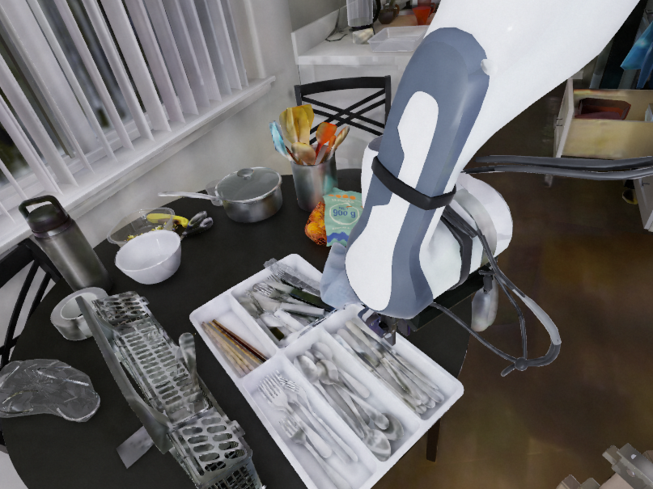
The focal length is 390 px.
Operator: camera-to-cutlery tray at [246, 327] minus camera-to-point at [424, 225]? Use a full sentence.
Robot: The difference in camera distance, the cutlery tray at [246, 327] minus the point at [424, 225], is 557 millimeters.
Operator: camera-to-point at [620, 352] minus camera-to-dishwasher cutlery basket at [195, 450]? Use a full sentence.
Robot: The difference in camera distance, the point at [620, 352] minus the dishwasher cutlery basket at [195, 450], is 904 millimeters.
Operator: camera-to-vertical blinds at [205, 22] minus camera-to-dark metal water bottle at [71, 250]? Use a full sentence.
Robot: The difference in camera distance, the vertical blinds at [205, 22] minus the dark metal water bottle at [71, 250], is 623 millimeters.
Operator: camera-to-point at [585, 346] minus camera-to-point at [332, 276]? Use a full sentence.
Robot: The difference in camera distance, the point at [585, 346] minus the point at [332, 276], is 663 millimeters.
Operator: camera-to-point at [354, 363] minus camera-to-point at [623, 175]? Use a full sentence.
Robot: The difference in camera distance, the point at [354, 363] minus the point at [623, 175], is 487 millimeters.
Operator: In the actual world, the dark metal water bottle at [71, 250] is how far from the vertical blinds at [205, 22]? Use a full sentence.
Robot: Between the dark metal water bottle at [71, 250] and the vertical blinds at [205, 22], the distance is 1087 millimeters.
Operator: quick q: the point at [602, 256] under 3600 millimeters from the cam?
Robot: yes
